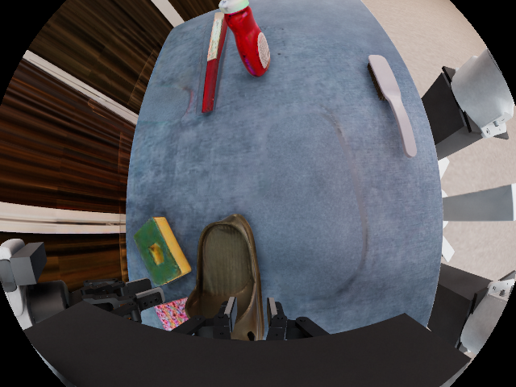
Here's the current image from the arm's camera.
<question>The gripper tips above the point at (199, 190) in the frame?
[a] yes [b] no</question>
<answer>[b]</answer>
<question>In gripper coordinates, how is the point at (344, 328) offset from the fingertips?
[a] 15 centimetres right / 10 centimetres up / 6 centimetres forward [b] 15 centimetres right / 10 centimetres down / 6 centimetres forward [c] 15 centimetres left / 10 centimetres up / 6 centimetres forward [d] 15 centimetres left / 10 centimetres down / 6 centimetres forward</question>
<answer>[b]</answer>
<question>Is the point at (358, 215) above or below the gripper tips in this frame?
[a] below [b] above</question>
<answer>[b]</answer>
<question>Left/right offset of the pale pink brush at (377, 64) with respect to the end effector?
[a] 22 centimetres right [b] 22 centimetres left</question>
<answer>[a]</answer>
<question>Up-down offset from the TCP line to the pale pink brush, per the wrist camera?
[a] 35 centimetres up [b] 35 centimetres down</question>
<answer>[a]</answer>
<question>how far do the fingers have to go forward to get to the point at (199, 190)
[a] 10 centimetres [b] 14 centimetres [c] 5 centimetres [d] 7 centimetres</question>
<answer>[b]</answer>
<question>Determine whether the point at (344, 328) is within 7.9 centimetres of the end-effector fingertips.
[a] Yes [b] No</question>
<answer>[b]</answer>
